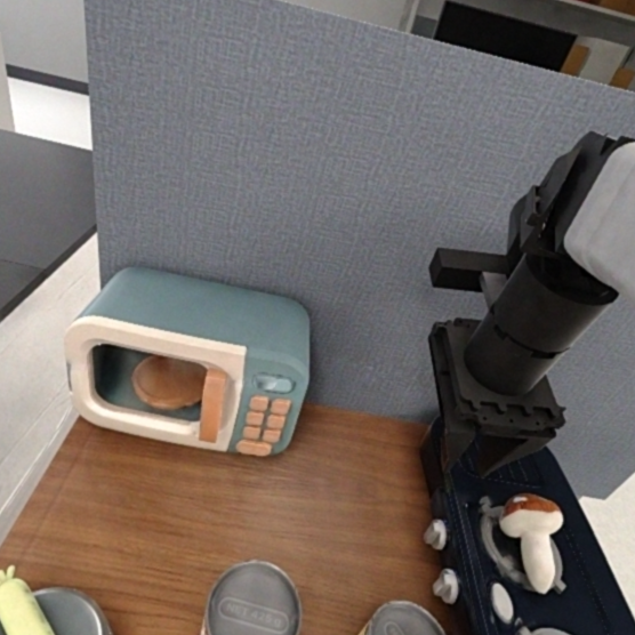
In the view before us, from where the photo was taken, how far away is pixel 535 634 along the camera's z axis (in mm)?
378

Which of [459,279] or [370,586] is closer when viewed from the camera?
[459,279]

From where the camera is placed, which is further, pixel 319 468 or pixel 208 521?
pixel 319 468

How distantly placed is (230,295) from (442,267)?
222 millimetres

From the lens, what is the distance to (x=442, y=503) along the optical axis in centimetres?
47.5

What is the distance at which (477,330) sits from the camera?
0.339 meters

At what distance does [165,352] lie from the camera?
1.340ft

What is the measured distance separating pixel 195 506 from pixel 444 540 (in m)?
0.247

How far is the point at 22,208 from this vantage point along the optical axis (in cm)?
70.8

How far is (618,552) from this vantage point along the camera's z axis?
4.404 feet

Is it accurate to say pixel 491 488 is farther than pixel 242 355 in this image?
Yes

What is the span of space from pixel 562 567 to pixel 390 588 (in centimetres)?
16.9

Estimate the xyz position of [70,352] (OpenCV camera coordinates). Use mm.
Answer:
(-237, 33, 418)

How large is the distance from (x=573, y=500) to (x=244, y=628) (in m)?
0.387

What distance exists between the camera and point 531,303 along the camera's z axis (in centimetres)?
27.9

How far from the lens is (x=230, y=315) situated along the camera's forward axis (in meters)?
0.447

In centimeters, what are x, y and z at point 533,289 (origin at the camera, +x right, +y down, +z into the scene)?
(13.1, -1.7, 27.5)
